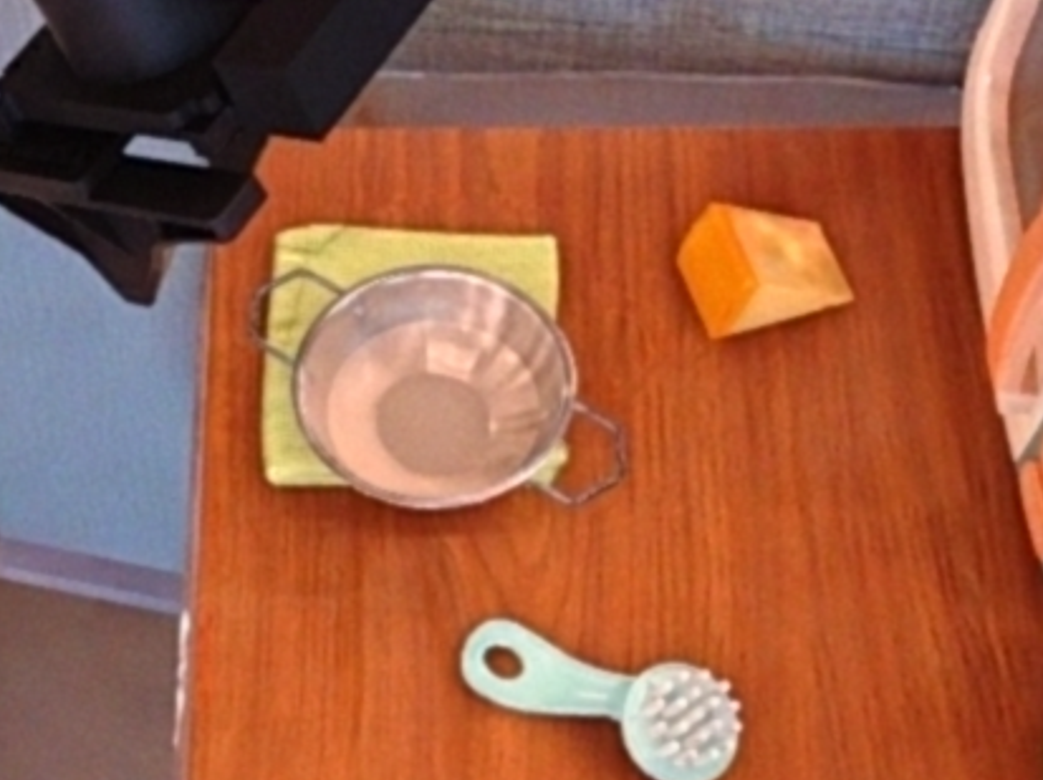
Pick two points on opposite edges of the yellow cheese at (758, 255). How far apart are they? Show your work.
Real size ≈ 4.3 cm
Opposite edges: (745, 209), (776, 320)
Size in the image = √((776 − 745)² + (320 − 209)²) = 115 px
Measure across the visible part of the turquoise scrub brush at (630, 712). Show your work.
Real size ≈ 9.4 cm
Opposite edges: (462, 671), (737, 739)
Size in the image = √((737 − 462)² + (739 − 671)²) = 283 px
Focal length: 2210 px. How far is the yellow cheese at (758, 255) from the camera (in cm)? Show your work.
Distance = focal length × real size / size in the image = 2210 × 4.3 / 115 = 82.6 cm
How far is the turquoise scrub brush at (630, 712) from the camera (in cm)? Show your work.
Distance = focal length × real size / size in the image = 2210 × 9.4 / 283 = 73.4 cm
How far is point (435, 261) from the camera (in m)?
0.829
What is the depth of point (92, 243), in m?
0.707
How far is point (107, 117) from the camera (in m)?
0.634
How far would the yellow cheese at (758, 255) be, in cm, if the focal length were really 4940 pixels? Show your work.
Distance = focal length × real size / size in the image = 4940 × 4.3 / 115 = 184.7 cm
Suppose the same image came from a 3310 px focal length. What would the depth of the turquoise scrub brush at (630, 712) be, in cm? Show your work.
Distance = focal length × real size / size in the image = 3310 × 9.4 / 283 = 109.9 cm
